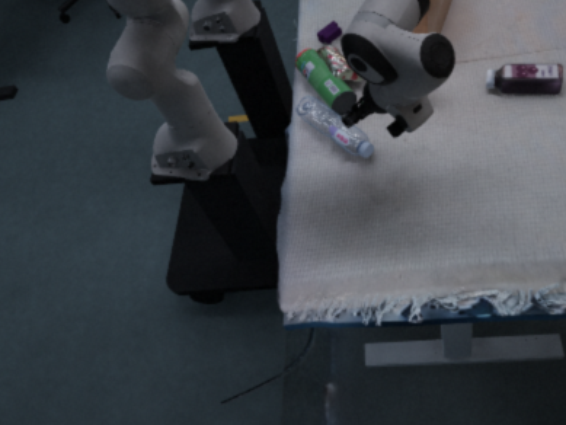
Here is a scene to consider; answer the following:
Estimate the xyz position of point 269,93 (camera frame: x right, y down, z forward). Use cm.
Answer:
(-4.3, -38.7, 178.7)

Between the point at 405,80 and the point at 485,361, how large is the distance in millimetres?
1067

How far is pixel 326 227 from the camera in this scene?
3.840 ft

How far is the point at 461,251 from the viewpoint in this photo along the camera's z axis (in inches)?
41.66

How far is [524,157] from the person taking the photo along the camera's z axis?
1.137 meters

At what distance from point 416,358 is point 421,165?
0.721 metres

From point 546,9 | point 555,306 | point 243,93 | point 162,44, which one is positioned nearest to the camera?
point 555,306

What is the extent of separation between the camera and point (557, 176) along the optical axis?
1.091m

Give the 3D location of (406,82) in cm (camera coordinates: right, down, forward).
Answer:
(20.0, -21.0, 87.5)

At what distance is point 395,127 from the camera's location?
1002mm

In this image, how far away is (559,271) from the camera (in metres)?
0.985

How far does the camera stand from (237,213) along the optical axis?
147.7 centimetres

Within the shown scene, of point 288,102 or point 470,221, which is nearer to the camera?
point 470,221

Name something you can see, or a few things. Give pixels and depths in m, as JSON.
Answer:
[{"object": "clear plastic bottle", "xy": [345, 136], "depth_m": 1.228}, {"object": "dark purple bottle", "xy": [536, 76], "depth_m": 1.191}, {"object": "green can", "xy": [329, 83], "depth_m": 1.316}]

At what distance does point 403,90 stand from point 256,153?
1.266 metres

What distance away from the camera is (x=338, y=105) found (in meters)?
1.311

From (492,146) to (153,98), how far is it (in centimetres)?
72.5

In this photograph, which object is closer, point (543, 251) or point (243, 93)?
point (543, 251)
